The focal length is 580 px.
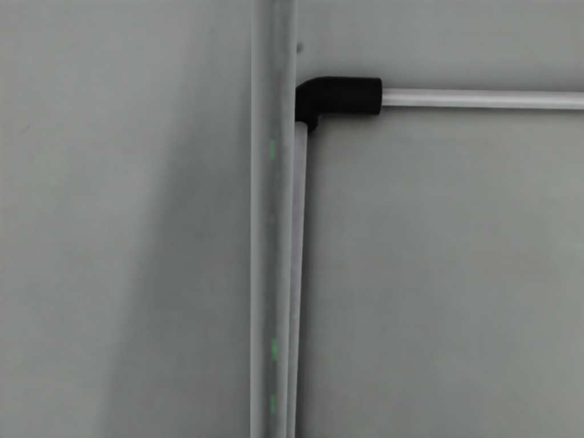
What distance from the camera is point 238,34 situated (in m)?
0.17

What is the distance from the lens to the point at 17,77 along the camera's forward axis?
0.17 m

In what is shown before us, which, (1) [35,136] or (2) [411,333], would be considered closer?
(2) [411,333]

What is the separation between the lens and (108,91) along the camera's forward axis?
16.7cm

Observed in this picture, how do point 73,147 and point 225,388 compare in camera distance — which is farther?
point 73,147

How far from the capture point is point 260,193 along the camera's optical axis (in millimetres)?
60

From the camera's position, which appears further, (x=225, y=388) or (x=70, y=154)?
(x=70, y=154)

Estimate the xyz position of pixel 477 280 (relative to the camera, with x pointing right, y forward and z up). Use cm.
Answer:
(4.4, 14.0, -1.5)

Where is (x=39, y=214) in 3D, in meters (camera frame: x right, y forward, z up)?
(-0.066, 0.152, 0.001)

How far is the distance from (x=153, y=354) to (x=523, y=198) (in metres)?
0.10

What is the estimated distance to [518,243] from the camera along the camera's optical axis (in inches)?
5.62

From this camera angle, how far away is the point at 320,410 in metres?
0.13

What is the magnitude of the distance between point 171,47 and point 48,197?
2.22 inches

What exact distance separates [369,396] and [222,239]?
5.2cm

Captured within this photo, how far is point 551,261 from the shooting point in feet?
0.46

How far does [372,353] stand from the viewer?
13.4 centimetres

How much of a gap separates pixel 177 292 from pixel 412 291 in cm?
5.7
